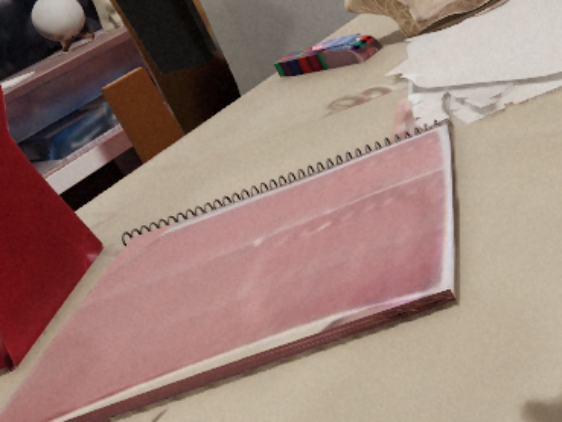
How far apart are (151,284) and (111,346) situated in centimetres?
6.6

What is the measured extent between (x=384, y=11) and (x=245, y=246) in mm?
429

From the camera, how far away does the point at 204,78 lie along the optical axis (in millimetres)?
1295

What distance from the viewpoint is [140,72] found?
4.634 ft

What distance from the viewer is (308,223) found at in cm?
55.6

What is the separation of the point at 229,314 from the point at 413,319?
12.6 cm

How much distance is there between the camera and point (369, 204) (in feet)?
1.750

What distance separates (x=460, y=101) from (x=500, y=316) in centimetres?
30.7

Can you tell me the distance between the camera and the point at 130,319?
55.8 centimetres

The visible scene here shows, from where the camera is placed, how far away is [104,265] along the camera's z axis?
0.697m

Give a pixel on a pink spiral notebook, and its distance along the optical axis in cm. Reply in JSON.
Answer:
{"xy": [113, 349], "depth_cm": 53.1}

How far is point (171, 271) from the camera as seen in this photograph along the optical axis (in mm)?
594

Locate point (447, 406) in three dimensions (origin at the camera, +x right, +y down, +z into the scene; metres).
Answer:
(0.072, 0.084, 0.346)

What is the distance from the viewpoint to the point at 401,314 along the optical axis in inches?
16.40

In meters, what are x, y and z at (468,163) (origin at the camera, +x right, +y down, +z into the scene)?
(0.130, -0.032, 0.539)
